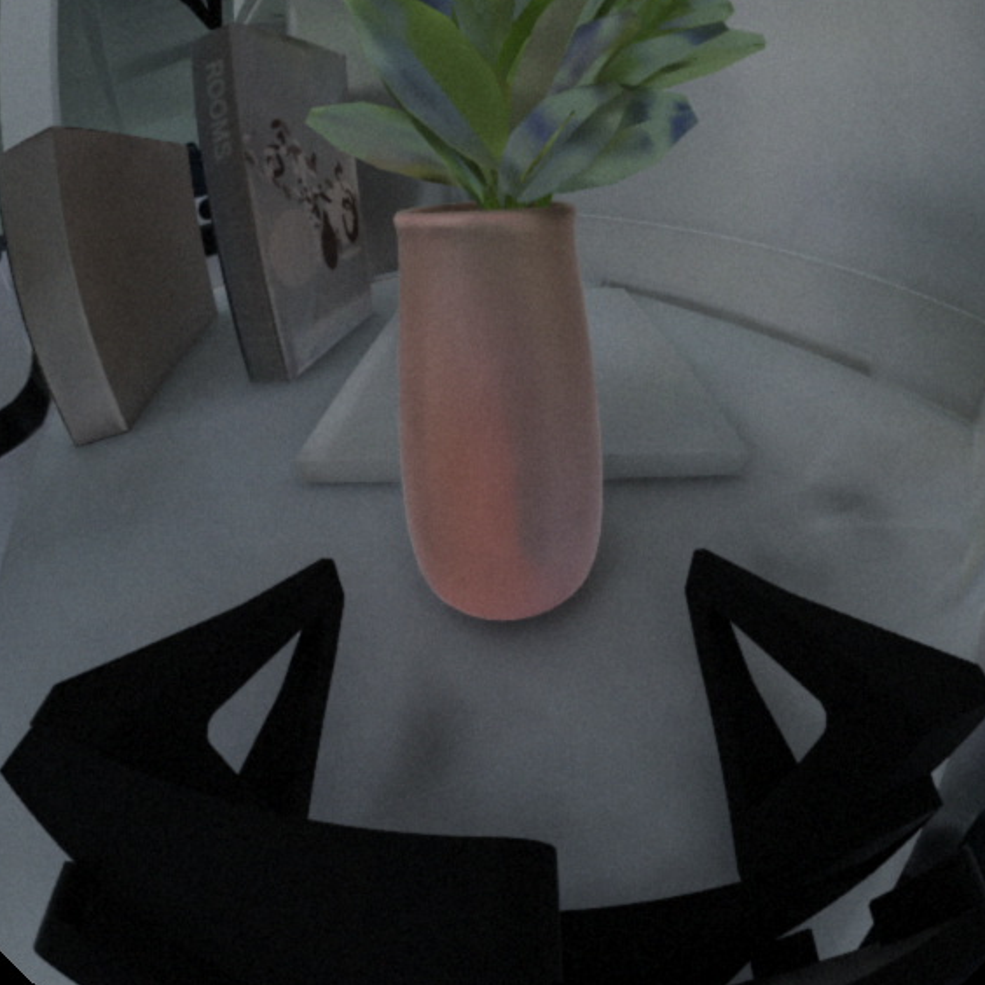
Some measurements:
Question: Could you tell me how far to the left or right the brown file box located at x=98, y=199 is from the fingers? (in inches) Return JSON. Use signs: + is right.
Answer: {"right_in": -12.0}

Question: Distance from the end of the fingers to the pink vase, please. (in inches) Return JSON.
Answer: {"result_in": 1.7}

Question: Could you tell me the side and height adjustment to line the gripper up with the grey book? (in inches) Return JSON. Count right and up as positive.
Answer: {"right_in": -6.3, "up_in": 4.4}

